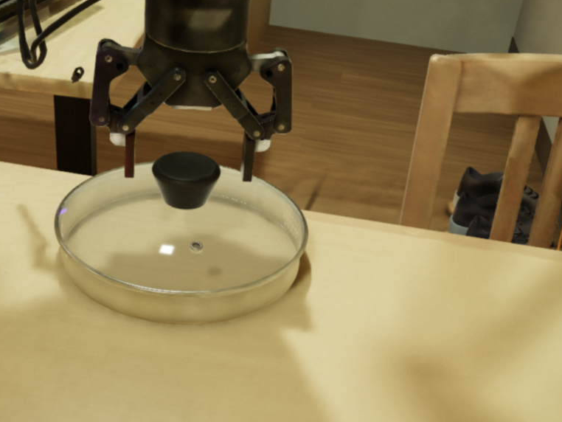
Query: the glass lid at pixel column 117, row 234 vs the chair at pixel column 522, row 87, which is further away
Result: chair
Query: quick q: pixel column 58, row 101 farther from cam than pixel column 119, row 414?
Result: yes
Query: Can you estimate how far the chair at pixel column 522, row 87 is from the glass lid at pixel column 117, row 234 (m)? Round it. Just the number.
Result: 0.50
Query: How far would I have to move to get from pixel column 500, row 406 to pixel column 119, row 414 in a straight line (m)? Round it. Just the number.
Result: 0.26
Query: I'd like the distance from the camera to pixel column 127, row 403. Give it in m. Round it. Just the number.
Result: 0.53
